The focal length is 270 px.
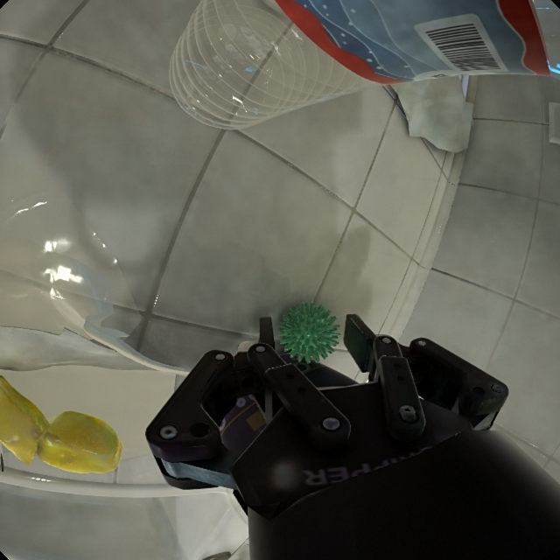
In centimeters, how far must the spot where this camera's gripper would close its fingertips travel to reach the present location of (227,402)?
7.6

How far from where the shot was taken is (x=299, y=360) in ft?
0.545

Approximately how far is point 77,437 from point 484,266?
35.7cm

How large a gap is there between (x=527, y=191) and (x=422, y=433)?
28.7 centimetres

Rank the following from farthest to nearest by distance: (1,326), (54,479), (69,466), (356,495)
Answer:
(54,479) → (69,466) → (1,326) → (356,495)

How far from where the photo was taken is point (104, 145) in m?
0.096

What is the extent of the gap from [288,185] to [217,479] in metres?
0.152

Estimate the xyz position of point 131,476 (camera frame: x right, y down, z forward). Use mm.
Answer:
(-124, 164, 157)

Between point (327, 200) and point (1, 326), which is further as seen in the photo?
point (327, 200)

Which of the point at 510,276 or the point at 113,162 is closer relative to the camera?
the point at 113,162

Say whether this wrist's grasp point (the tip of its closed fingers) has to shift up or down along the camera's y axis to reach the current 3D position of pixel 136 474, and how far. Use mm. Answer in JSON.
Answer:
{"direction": "down", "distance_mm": 131}

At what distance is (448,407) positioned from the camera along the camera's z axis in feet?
0.322

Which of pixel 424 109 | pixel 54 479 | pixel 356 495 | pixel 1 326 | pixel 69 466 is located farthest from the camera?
pixel 424 109

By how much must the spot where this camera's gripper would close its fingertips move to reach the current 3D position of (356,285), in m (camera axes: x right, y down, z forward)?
(0.047, -0.027, 0.049)

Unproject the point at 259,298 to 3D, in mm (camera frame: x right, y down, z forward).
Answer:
(-13, 12, 172)

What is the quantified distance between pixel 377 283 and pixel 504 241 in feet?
0.489

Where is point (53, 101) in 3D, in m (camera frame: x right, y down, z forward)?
(-0.106, -0.083, 0.073)

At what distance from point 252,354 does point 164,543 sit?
562 mm

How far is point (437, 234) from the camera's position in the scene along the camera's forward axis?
268 mm

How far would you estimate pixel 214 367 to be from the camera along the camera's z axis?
10.5 centimetres

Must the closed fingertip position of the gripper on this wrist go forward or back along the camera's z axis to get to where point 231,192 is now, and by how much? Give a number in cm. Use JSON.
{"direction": "back", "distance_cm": 3.2}

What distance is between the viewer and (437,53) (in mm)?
29

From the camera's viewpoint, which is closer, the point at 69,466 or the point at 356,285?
the point at 69,466

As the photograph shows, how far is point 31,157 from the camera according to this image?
0.252ft

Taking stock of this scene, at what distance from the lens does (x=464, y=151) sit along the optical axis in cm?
25.5

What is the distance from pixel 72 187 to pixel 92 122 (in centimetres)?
3.3

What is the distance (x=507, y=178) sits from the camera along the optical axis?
20.8 centimetres
